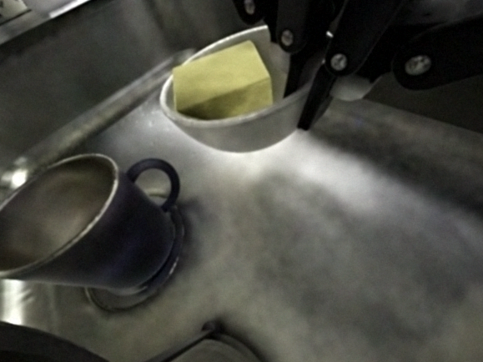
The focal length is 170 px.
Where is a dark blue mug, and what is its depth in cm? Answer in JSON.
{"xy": [104, 229], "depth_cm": 11.0}
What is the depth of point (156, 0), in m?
0.293
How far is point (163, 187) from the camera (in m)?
0.221
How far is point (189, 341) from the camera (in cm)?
9.9
